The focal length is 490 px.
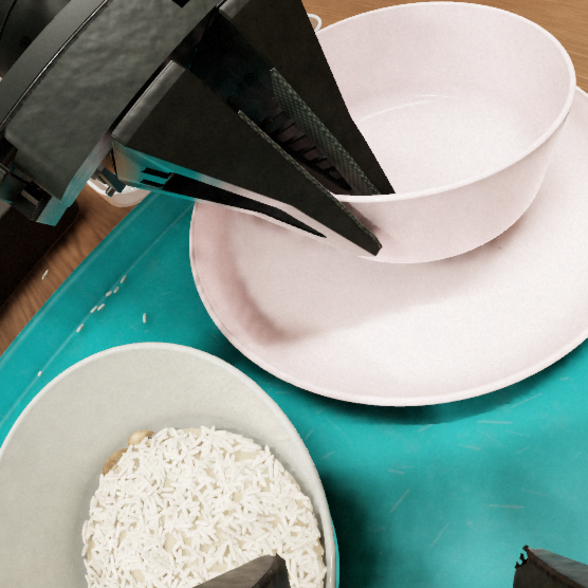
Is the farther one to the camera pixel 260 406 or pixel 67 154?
pixel 260 406

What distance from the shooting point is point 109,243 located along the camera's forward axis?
0.232 meters

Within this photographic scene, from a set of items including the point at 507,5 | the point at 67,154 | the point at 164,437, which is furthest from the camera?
the point at 507,5

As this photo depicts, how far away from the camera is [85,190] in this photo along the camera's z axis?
11.78 inches

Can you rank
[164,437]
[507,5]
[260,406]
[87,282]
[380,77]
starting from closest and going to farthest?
[260,406] → [164,437] → [380,77] → [87,282] → [507,5]

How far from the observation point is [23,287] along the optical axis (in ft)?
0.885

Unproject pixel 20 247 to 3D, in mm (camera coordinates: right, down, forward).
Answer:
(-161, -23, 256)

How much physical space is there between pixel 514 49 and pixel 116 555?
0.240 metres

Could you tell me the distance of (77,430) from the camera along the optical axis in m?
0.159

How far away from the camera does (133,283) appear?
230 mm

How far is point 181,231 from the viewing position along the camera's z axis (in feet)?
0.782

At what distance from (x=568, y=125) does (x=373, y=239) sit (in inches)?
5.10

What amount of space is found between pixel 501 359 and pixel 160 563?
5.21 inches

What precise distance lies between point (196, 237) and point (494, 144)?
5.07 inches

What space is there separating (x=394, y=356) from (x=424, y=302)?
23mm

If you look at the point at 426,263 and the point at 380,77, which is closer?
the point at 426,263

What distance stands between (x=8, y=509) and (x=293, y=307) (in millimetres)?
130

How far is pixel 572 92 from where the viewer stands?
0.121 m

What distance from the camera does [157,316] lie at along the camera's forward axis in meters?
0.214

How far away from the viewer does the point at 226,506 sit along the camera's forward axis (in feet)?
0.480

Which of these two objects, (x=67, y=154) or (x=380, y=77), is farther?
(x=380, y=77)

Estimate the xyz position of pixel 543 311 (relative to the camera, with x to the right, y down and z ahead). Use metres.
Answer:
(0.086, 0.007, 0.155)

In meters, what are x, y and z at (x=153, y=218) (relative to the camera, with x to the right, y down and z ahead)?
(-0.071, -0.037, 0.239)
